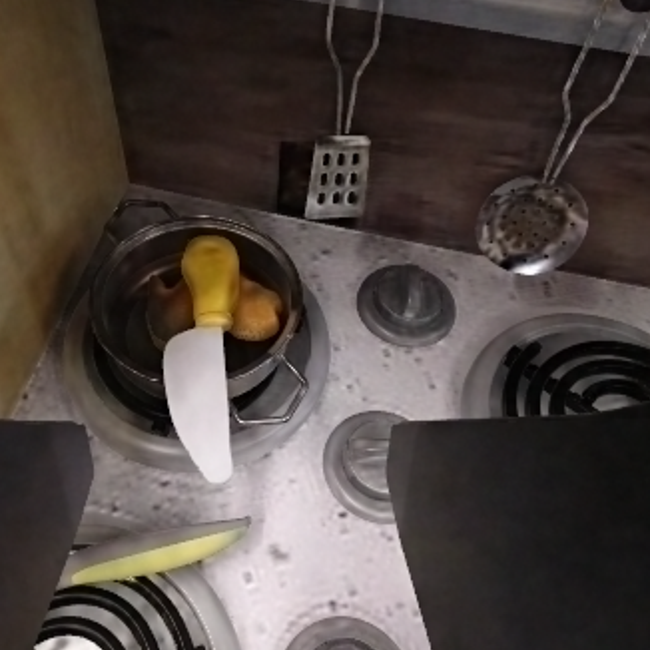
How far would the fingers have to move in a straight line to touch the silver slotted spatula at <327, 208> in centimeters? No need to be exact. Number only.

24

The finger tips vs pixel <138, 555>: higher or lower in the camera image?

higher

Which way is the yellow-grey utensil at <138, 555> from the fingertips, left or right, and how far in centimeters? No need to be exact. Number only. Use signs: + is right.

-4

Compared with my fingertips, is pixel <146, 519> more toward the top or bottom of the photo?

bottom

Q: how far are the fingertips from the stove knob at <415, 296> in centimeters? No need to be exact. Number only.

24

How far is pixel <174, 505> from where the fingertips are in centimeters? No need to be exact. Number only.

19

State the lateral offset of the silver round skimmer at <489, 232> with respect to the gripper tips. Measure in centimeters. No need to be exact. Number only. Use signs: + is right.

12

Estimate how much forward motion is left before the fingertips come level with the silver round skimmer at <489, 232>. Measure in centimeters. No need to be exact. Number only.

22

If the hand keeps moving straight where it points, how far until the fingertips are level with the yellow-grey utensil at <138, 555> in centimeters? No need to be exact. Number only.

7

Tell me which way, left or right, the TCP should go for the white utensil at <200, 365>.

left

